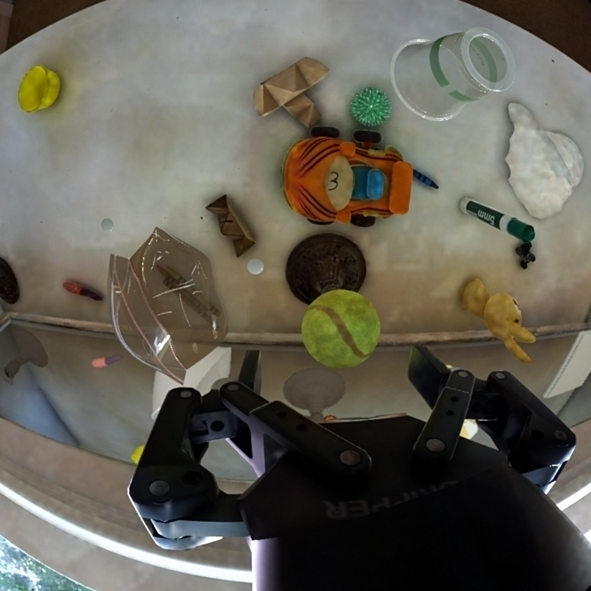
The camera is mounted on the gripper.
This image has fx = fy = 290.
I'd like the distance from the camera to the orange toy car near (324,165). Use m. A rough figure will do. 0.23 meters
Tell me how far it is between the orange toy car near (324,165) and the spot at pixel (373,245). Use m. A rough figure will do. 0.13 meters
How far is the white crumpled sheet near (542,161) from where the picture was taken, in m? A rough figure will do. 0.21 meters
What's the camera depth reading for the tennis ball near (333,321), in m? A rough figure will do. 0.21 meters
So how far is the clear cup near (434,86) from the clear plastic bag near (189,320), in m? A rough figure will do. 0.33 meters
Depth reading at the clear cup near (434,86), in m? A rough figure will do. 0.19 meters
